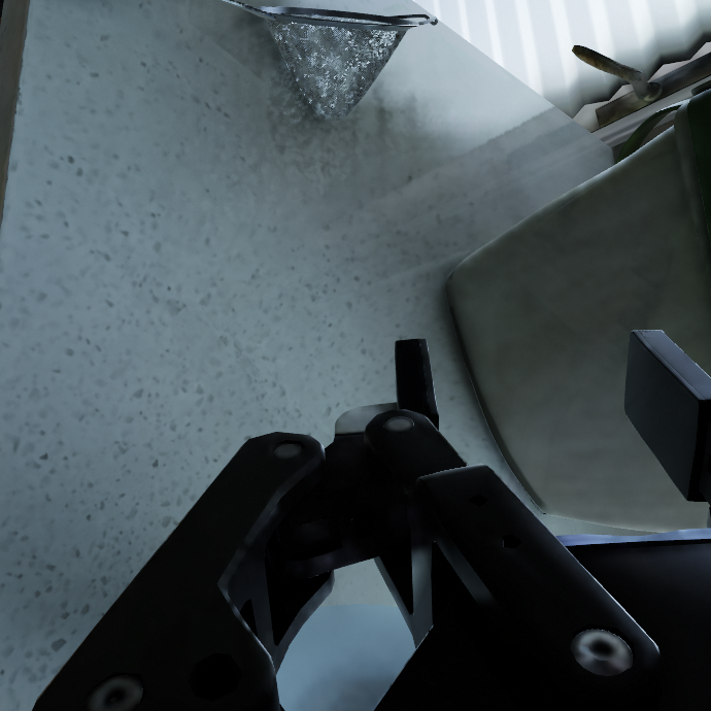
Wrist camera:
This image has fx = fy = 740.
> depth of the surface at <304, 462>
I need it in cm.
around 11.6 cm
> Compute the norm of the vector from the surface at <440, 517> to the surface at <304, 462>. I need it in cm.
around 2.8 cm
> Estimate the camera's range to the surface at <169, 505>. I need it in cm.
around 33.2 cm
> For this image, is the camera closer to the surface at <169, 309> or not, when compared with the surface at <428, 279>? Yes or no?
yes
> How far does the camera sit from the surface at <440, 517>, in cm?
around 9.5 cm
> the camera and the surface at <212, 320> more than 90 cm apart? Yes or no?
no
